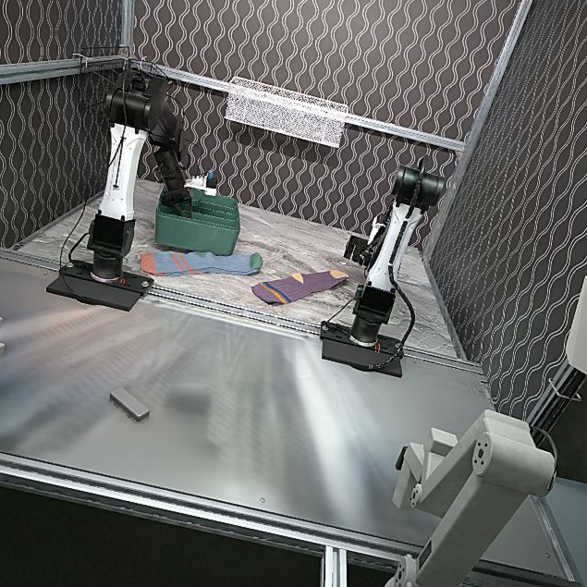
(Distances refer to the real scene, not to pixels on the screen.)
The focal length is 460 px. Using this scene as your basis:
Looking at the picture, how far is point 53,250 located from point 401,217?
84.8 centimetres

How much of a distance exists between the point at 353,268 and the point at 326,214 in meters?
0.387

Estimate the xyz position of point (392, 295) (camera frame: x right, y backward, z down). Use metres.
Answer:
(0.217, -1.016, 0.004)

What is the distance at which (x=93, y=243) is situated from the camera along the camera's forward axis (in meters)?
1.036

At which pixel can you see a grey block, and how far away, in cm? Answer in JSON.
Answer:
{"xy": [124, 397], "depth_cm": 76.8}

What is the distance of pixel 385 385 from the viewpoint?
0.977 meters

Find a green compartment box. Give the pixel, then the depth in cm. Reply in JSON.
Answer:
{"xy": [211, 228], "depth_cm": 125.4}

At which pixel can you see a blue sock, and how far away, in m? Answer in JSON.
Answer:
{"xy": [172, 263], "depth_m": 1.218}

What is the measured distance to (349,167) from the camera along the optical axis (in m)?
1.695

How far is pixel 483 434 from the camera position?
40.2cm

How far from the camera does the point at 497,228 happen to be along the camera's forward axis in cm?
119.9

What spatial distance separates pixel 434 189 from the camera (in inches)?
35.47

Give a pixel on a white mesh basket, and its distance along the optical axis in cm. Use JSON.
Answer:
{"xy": [265, 128], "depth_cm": 151.9}

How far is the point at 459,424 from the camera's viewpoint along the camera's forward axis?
924 mm

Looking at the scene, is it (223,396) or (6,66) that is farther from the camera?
(6,66)

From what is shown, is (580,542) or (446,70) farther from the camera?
(446,70)

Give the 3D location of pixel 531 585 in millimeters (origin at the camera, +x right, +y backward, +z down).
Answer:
(340, -661, 416)

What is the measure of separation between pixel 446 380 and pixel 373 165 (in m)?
0.918

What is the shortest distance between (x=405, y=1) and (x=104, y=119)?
1043 millimetres

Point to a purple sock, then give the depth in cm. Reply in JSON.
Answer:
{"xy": [281, 287], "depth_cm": 124.0}

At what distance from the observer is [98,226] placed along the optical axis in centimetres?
100.8

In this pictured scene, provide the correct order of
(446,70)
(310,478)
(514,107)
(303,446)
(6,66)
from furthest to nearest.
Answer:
(446,70) → (514,107) → (6,66) → (303,446) → (310,478)
